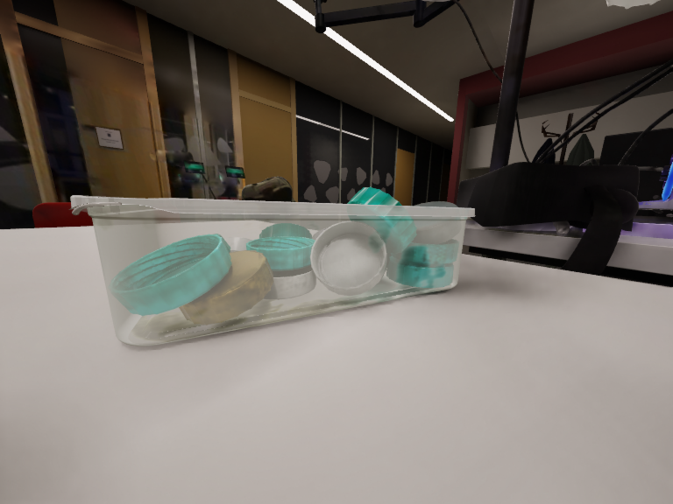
### How far back from the lens is the black case @ (x=584, y=203)?
Maybe 9.6 inches.

### Tell me how far into the scene the point at (x=556, y=203) sits, measured from the camera.
The point at (x=556, y=203) sits about 9.7 inches away.

### Please give distance of the black case @ (x=584, y=203) from the point at (x=519, y=5).
Best guess: 19.7 inches.

### Is the clear lunchbox @ (x=172, y=284) farther from the camera than the point at (x=576, y=175), or is it the other way around?
The point at (x=576, y=175) is further.

